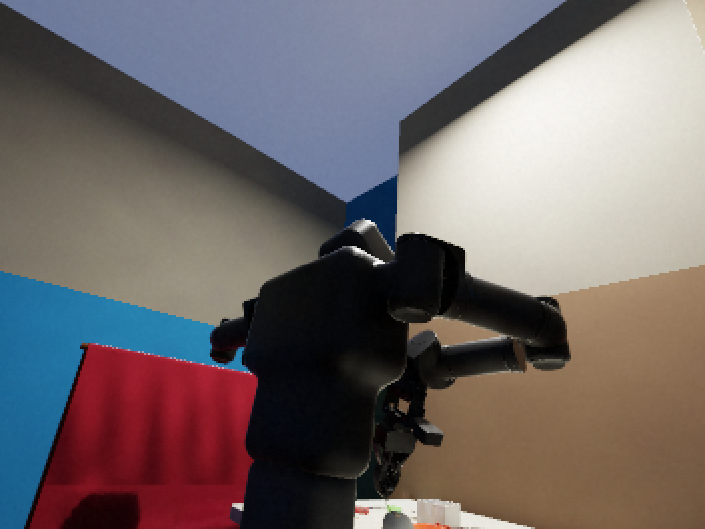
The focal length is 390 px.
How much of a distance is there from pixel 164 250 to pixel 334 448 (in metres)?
1.947

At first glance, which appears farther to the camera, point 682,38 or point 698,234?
point 682,38

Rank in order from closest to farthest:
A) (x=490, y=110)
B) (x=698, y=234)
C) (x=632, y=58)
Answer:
1. (x=698, y=234)
2. (x=632, y=58)
3. (x=490, y=110)

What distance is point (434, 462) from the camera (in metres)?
1.566

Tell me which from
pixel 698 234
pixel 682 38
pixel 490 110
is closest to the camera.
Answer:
pixel 698 234

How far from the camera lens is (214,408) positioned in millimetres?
1423

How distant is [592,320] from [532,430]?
418 millimetres

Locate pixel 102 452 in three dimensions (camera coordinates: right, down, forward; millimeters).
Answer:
(-785, 589, 1138)

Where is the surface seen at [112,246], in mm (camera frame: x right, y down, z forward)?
(-1294, -92, 1994)

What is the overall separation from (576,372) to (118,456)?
1500 millimetres

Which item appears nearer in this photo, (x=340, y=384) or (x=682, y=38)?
(x=340, y=384)

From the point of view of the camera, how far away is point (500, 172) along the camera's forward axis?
181.2cm

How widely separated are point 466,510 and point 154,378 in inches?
47.95

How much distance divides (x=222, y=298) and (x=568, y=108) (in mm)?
2012

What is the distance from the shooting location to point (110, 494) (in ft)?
3.705

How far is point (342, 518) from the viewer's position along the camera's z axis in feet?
1.991

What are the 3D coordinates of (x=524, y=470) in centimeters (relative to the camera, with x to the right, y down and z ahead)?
(56.8, 69.3, 131.5)

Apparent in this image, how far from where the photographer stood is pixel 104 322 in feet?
6.144

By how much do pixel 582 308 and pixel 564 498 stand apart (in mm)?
599

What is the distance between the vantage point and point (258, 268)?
2606mm

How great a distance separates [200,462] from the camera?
1326 millimetres

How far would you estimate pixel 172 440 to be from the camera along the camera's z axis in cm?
127.2

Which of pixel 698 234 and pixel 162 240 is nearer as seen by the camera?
pixel 698 234
